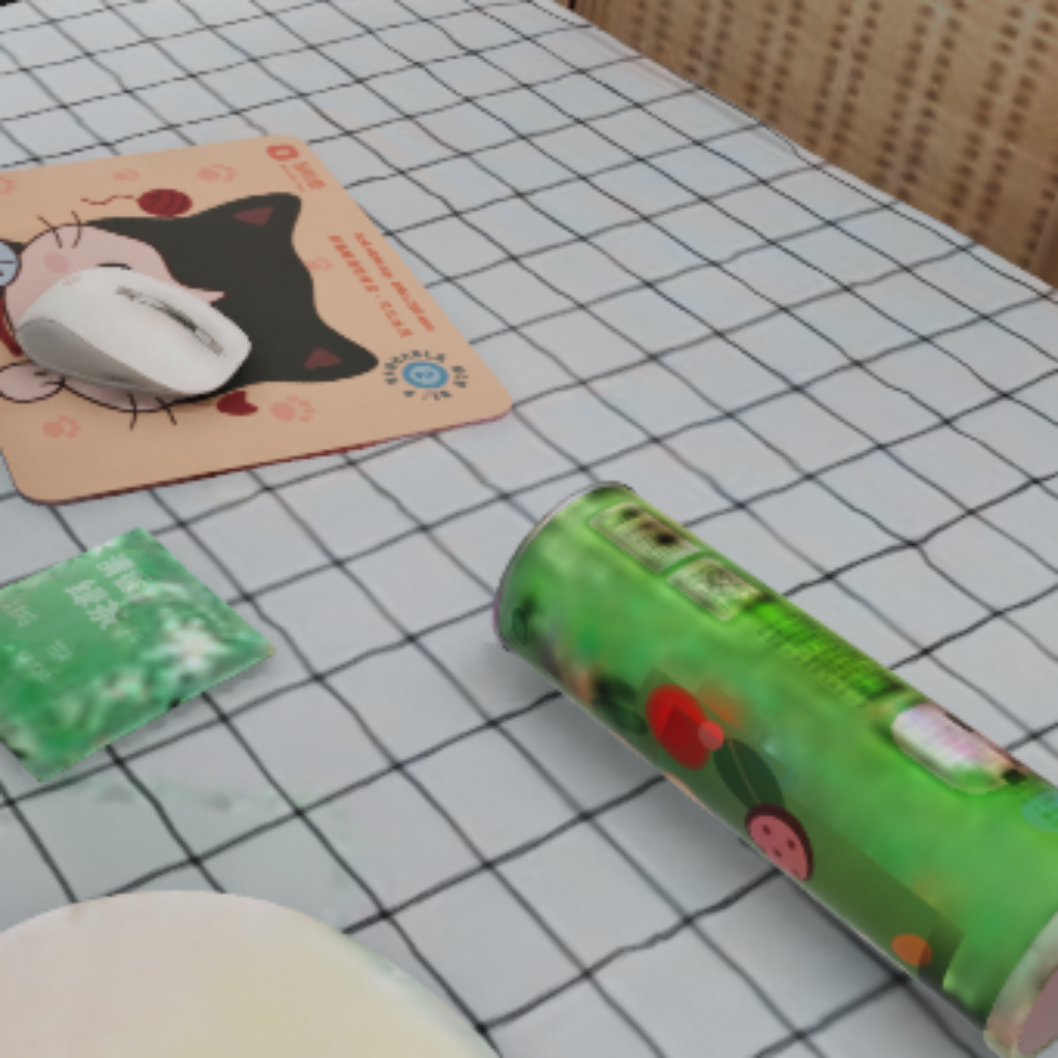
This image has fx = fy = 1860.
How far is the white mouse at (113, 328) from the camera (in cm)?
78.5
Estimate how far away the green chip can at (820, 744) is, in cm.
55.9
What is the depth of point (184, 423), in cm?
74.5
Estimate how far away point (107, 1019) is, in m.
0.510
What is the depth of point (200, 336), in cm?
75.9
